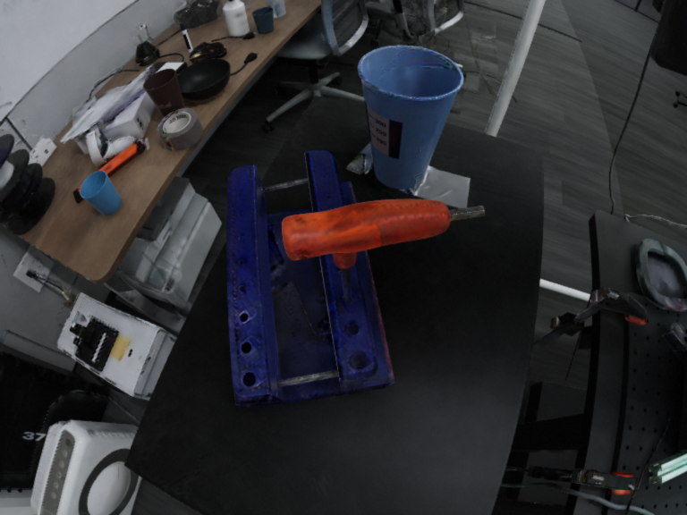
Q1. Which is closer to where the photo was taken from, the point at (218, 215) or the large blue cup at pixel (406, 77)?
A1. Pretty sure it's the large blue cup at pixel (406, 77).

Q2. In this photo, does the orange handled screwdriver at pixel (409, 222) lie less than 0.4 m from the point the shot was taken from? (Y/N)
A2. Y

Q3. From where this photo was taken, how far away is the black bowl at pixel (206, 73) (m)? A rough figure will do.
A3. Maybe 0.90 m.

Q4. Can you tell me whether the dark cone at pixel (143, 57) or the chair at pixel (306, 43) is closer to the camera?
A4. The dark cone is closest.

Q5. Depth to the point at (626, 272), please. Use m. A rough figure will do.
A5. About 0.41 m from the camera.

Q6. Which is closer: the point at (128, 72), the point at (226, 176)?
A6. Looks like the point at (128, 72).

